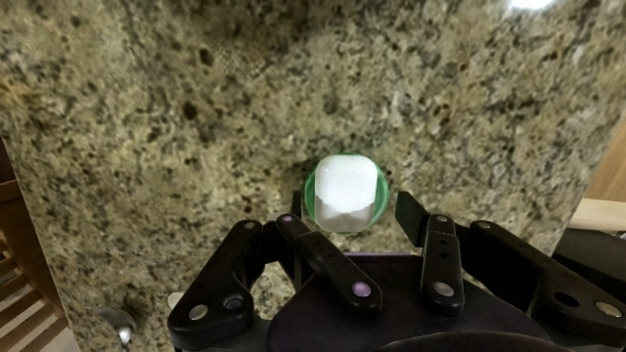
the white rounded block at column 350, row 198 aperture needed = 43mm
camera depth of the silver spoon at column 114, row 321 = 246mm
